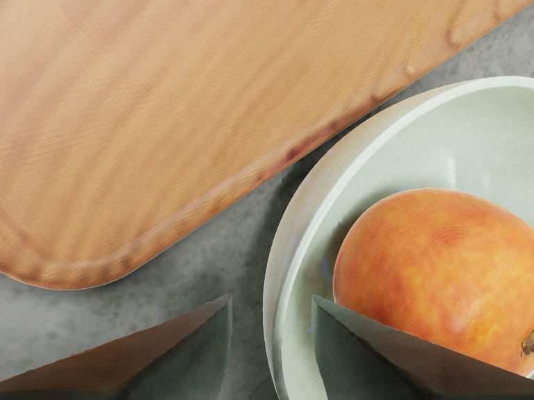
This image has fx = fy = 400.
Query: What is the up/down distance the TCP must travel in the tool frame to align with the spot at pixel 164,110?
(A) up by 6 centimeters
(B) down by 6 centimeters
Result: A
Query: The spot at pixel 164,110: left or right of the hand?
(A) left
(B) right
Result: A
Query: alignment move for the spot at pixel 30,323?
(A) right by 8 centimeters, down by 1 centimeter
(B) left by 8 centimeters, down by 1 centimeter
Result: B
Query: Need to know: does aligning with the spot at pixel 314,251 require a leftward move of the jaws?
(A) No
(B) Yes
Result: A
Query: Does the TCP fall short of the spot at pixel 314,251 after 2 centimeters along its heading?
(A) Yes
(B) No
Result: A
